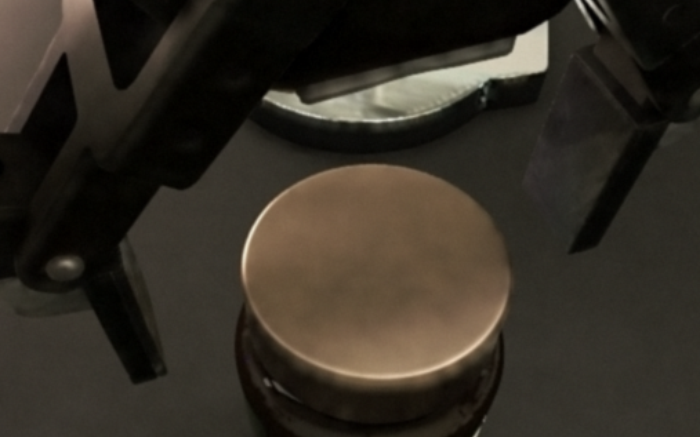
Quick one: the spot at (268,248) nearer the lens than the spot at (97,139)? No.
Check which of the spot at (300,3) and the spot at (645,225) is farther from the camera. Of the spot at (300,3) and the spot at (645,225), the camera is farther from the spot at (645,225).
Can you tell me whether the spot at (274,356) or the spot at (675,170) is closer to the camera? Comparing the spot at (274,356) and the spot at (675,170), the smaller distance from the camera belongs to the spot at (274,356).
Find the distance between the spot at (599,434) and the camera. The distance between the lens and the spot at (599,434) is 9.5 inches.
How far is the spot at (599,434) to the spot at (274,356)? Between the spot at (599,434) and the spot at (274,356), the distance is 6.1 inches.
